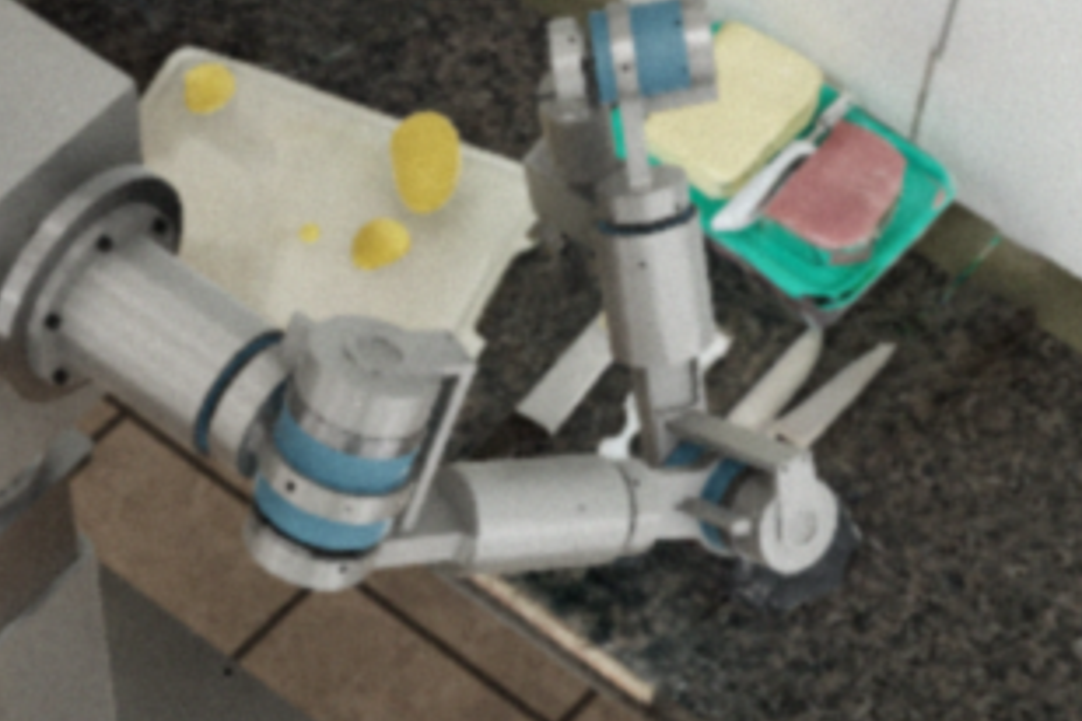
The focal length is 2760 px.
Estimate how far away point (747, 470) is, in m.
1.838
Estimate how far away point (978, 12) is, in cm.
218.1
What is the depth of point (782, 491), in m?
1.805
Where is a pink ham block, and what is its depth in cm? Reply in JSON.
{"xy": [835, 204], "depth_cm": 225.6}
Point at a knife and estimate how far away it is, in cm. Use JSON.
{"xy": [761, 411], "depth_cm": 224.0}
